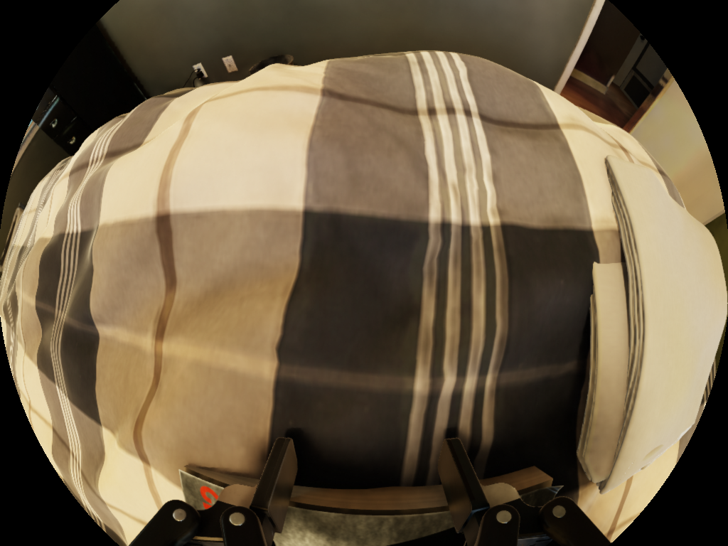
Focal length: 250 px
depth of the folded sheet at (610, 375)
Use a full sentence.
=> The range from the camera to the folded sheet at (610, 375) is 7 cm.
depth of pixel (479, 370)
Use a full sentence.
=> The range from the camera to pixel (479, 370) is 10 cm.
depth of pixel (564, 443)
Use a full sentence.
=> The range from the camera to pixel (564, 443) is 8 cm.
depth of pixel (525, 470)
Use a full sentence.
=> The range from the camera to pixel (525, 470) is 8 cm.
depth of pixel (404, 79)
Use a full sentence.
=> The range from the camera to pixel (404, 79) is 13 cm.
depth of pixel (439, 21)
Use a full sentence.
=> The range from the camera to pixel (439, 21) is 70 cm.
